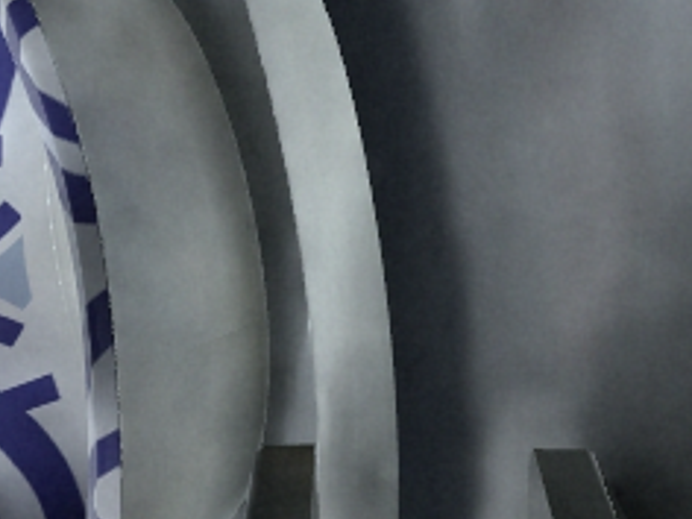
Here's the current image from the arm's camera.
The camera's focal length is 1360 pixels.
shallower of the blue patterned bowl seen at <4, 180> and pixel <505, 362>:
Pixel <505, 362>.
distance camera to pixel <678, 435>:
13.5 centimetres.
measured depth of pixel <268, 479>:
13.4 centimetres.
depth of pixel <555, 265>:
14.9 centimetres.
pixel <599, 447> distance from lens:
14.7 centimetres.
